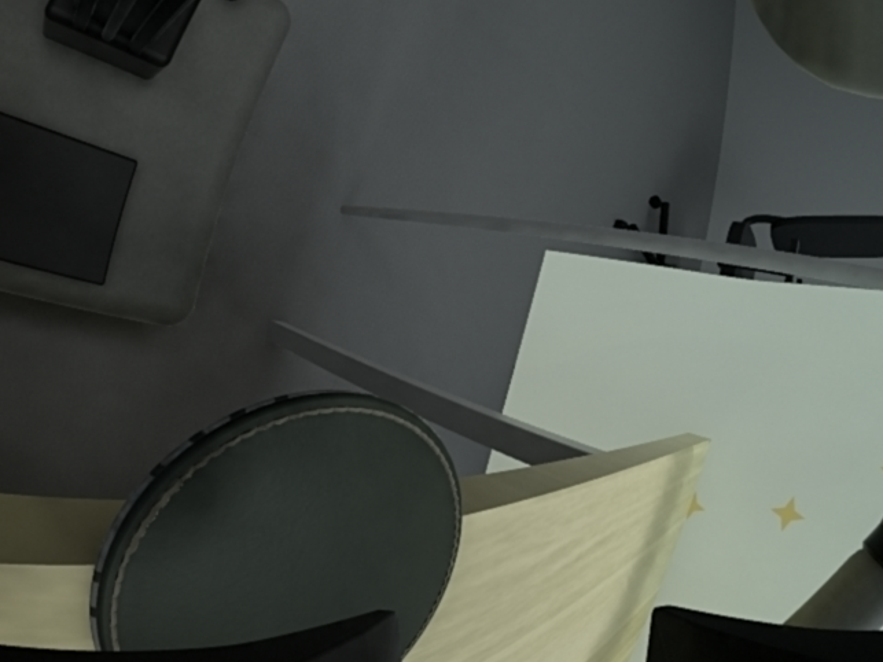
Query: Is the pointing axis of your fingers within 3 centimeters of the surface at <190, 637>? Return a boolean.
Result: False
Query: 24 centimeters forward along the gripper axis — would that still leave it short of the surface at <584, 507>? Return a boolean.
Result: False
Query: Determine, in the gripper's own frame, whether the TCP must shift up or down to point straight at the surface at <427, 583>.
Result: down
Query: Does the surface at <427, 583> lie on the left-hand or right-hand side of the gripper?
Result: left
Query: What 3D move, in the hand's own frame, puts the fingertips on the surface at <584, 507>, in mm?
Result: right by 34, down by 32, forward by 161
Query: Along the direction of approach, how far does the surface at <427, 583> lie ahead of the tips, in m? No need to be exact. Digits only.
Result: 0.07
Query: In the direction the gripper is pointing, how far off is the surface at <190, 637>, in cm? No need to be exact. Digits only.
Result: 1
